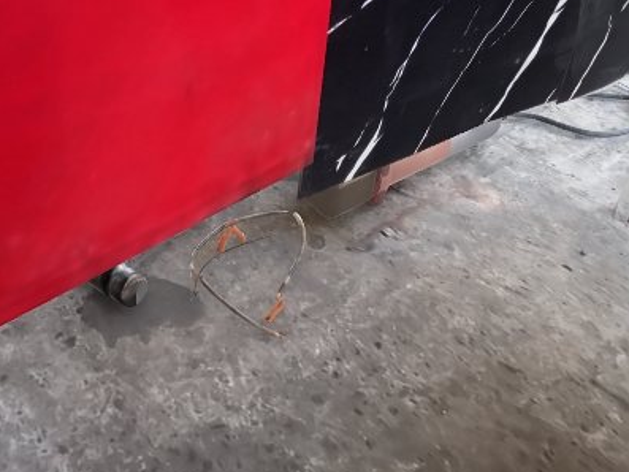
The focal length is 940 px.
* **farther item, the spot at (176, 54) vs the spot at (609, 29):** The spot at (609, 29)
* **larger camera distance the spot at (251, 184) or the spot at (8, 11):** The spot at (251, 184)
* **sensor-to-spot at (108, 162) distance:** 57cm
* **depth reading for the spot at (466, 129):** 83cm
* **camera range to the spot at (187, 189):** 64cm
